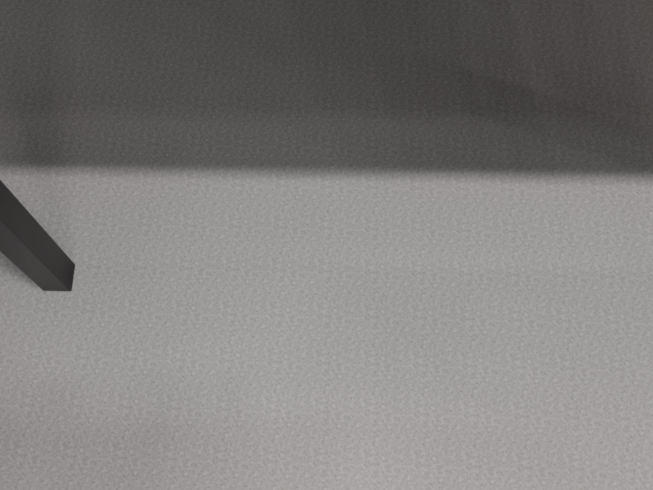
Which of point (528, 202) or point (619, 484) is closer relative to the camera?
point (619, 484)

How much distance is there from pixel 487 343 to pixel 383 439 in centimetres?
18.9

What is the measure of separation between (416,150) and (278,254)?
255mm

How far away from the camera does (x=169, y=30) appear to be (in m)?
1.223

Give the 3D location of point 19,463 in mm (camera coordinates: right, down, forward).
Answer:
(-389, 277, 986)

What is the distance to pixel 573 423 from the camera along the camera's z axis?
3.299ft

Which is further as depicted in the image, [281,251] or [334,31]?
[334,31]

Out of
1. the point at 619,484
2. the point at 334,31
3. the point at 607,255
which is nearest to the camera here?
the point at 619,484

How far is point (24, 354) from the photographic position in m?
1.036

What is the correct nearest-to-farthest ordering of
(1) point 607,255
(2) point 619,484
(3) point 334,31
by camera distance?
(2) point 619,484 < (1) point 607,255 < (3) point 334,31

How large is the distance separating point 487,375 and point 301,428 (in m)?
0.252

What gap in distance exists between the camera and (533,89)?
1184 millimetres

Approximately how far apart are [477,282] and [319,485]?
13.49 inches

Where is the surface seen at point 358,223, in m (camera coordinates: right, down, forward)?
(0.045, -0.030, 1.105)

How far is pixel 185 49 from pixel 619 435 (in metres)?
0.827

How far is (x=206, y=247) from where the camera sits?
1.092 meters

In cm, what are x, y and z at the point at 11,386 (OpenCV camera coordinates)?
(-41.3, 18.5, 102.1)

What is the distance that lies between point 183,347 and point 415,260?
13.21 inches

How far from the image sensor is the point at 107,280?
107.4cm

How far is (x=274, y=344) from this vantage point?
3.420 feet

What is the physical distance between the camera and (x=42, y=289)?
106.3 cm

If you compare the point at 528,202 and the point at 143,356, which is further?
the point at 528,202

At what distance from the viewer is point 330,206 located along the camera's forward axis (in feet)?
3.657
